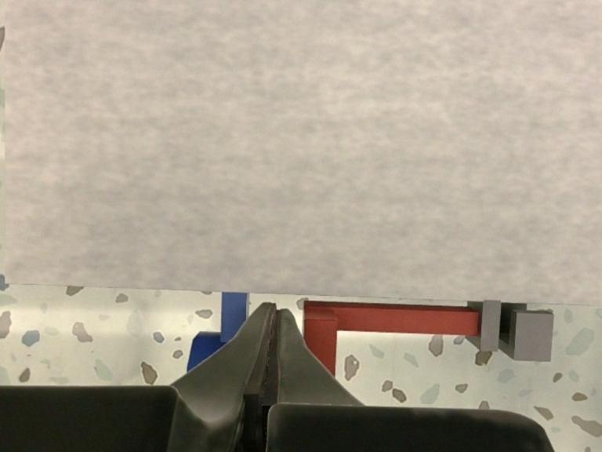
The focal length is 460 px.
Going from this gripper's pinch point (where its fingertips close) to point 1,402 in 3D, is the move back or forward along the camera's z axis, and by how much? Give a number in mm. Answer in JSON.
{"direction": "back", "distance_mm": 108}

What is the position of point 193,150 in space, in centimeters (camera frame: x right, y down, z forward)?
(-3.3, -2.3, 14.3)

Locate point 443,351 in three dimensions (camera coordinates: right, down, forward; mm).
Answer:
(116, 102, 377)

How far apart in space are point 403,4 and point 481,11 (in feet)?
0.079

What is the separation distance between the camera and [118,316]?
14.69 inches

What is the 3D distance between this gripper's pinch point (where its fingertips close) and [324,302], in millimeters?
21

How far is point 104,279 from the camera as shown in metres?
0.145

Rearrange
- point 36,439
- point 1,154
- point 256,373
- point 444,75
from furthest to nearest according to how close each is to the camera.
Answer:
point 1,154 > point 444,75 > point 256,373 > point 36,439

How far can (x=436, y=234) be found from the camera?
5.72 inches

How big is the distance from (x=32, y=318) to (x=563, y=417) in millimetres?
440

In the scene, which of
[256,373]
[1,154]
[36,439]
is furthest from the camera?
[1,154]

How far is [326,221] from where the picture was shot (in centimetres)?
14.5

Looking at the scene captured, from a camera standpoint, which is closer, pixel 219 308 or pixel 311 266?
pixel 311 266

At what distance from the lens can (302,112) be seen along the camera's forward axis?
143mm

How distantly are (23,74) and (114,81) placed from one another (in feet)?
0.091

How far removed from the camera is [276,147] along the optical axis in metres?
0.143

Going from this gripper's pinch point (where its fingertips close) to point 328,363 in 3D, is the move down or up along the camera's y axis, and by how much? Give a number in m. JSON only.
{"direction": "down", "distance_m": 0.019}

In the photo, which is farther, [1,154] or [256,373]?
[1,154]

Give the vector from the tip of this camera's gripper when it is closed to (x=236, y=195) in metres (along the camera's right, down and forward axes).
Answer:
(-0.013, -0.032, 0.003)

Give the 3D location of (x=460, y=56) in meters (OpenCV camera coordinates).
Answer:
(0.049, -0.052, 0.142)

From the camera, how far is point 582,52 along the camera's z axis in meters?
0.142

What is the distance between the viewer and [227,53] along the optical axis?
14.1cm

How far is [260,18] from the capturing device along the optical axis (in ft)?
0.462

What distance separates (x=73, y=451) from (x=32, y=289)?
1.306ft

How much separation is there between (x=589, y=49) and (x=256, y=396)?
0.468ft

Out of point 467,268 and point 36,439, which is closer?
point 36,439
